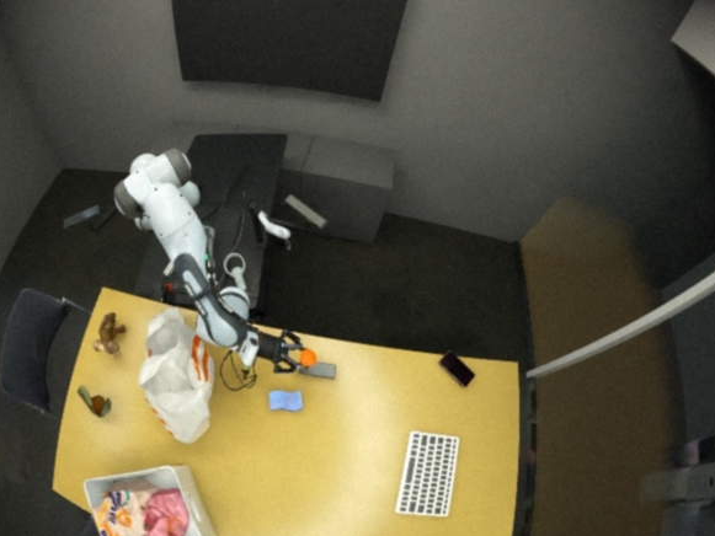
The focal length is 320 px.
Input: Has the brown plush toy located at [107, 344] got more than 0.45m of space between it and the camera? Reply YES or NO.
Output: YES
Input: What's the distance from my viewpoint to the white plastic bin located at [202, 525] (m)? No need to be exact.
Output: 0.66m
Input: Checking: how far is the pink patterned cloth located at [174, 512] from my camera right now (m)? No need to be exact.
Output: 0.71m
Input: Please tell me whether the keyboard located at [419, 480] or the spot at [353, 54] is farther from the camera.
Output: The spot at [353, 54]
